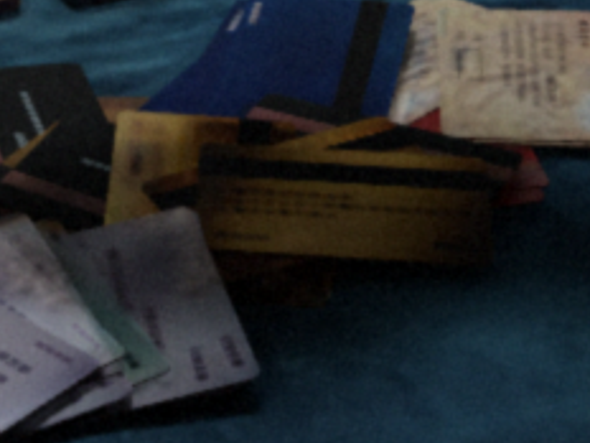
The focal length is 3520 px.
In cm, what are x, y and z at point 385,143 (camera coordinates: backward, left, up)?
(-105.9, -2.7, 2.3)

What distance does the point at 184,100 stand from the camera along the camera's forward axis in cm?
109.3

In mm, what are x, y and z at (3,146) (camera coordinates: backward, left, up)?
(-1057, 88, 23)

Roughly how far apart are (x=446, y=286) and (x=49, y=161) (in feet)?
0.42

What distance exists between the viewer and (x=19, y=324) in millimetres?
966

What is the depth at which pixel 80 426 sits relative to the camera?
94.4 cm

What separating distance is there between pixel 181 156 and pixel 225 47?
81mm

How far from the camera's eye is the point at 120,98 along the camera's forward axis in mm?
1106

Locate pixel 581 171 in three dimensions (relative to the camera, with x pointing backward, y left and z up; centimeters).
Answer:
(-106.6, -8.6, 1.5)

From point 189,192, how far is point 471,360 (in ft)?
0.36

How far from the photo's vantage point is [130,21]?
1160 millimetres

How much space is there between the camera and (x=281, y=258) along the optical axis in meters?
1.01

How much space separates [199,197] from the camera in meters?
1.03

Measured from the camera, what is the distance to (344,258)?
1.01 meters

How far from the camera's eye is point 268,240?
1.01m
